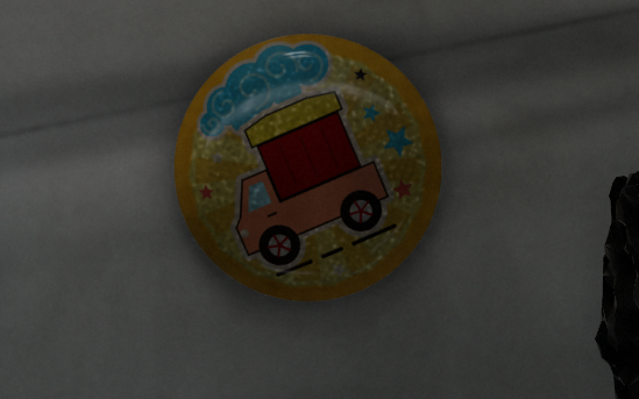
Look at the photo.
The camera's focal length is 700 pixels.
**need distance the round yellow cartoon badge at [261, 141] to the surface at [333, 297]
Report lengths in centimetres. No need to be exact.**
3

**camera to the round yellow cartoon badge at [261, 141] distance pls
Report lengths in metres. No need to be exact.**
0.11

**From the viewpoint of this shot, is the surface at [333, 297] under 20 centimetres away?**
Yes

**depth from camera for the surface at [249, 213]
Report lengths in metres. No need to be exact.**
0.11

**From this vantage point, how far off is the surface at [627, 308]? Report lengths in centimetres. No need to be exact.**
7

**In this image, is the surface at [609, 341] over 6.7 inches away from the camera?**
No

